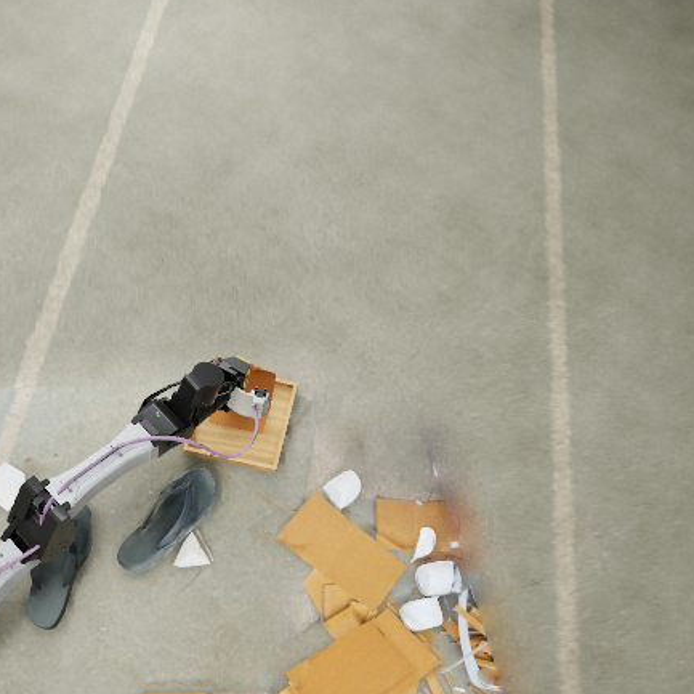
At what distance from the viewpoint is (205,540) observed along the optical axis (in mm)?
1509

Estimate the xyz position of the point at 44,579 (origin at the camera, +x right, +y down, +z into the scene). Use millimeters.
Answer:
(-571, 439, 1414)

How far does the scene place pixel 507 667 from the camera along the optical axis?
145.5 cm

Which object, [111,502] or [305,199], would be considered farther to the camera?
[305,199]

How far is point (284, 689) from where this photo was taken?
1384mm

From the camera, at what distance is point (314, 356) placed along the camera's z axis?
1.743 m

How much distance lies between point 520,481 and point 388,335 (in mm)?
458

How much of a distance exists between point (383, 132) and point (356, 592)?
4.158 feet

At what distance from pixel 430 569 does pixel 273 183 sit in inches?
41.91

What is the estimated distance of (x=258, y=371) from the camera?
153.0 cm

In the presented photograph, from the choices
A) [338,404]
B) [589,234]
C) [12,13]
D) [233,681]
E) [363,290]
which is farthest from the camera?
[12,13]

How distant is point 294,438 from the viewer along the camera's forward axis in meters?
1.638

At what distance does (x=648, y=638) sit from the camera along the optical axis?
1.514 m

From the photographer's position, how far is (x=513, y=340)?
1829 millimetres

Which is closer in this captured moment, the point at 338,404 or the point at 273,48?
the point at 338,404

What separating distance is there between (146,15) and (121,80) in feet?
0.917

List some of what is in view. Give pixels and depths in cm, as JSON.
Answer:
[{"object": "grey flip flop", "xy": [138, 556], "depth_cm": 145.3}, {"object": "foam offcut", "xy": [345, 488], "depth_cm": 157.3}, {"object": "heaped brown sheet", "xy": [411, 654], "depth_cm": 144.0}]

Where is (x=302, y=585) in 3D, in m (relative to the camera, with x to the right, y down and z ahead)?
(-0.090, 0.478, 1.487)
